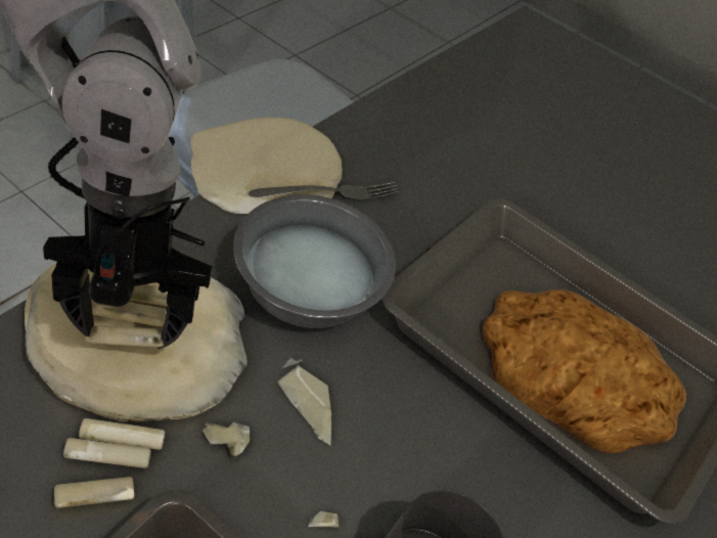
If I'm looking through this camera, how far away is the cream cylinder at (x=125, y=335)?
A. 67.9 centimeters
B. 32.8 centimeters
A.

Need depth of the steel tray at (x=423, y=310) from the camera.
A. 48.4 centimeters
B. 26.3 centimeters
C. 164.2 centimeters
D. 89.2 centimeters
D.

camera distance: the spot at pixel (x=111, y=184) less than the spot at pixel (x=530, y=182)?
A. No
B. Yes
B.

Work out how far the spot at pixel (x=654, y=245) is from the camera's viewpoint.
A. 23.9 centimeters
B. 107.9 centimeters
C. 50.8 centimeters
B.

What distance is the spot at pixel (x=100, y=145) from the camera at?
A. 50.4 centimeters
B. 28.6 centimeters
A.

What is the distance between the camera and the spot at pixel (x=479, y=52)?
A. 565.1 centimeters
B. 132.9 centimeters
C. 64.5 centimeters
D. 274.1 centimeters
B.

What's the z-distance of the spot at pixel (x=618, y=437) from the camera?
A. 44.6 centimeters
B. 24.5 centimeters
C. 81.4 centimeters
C.

